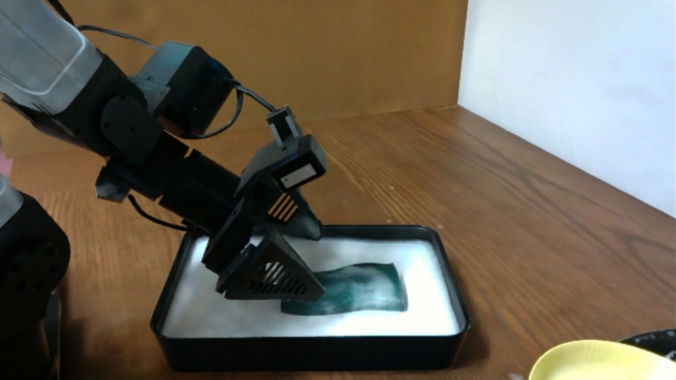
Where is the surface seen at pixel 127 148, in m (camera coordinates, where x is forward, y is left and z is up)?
(0.424, 0.153, 0.030)

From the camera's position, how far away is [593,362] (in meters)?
0.475

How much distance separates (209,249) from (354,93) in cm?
65.9

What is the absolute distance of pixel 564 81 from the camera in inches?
35.64

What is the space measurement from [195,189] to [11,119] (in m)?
0.555

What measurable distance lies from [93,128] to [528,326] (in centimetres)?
42.0

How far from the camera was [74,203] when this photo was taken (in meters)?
0.763

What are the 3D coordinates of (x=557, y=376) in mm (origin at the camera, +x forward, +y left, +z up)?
(457, -171, -146)

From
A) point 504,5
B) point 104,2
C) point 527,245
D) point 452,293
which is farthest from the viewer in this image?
point 504,5

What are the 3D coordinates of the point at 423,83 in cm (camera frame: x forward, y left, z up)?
(113.5, -16.5, 20.6)

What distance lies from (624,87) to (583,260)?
286 mm

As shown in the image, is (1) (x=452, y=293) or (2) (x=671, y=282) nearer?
(1) (x=452, y=293)

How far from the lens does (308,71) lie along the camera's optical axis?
1031 mm

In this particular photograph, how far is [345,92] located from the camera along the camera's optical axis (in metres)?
1.076

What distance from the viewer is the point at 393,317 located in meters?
0.523

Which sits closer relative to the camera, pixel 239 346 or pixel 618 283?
pixel 239 346

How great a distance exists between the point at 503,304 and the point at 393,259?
0.119 m

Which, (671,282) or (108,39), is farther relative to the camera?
(108,39)

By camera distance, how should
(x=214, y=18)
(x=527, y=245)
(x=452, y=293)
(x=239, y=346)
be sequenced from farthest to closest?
(x=214, y=18)
(x=527, y=245)
(x=452, y=293)
(x=239, y=346)

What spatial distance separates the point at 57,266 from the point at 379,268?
29.3 centimetres

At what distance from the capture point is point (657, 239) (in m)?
0.712

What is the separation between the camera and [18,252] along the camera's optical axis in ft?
1.223

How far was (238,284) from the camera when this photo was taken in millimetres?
464
